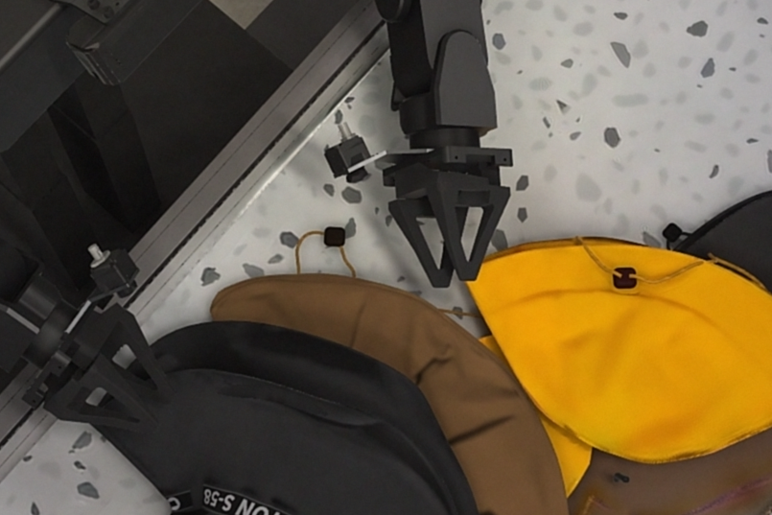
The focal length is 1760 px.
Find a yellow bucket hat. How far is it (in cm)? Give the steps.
Position in the image: (610, 338)
Opposite edges: (522, 386), (764, 286)
Apparent size = sqrt((764 - 522)^2 + (386 - 286)^2) = 262 px
Actual size ≈ 21.7 cm
Distance from the camera = focal length * actual size / apparent size = 1760 * 21.7 / 262 = 145.8 cm
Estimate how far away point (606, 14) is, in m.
1.615
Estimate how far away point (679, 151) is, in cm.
157.9
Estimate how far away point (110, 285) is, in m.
1.354
